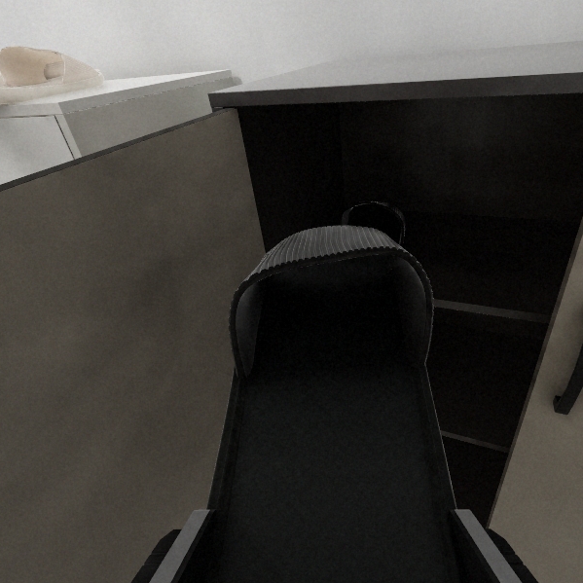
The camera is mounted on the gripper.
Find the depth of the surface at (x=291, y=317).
21.0 centimeters

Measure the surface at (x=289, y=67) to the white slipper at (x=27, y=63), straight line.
38.0 centimeters

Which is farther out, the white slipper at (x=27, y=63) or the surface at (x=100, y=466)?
The white slipper at (x=27, y=63)

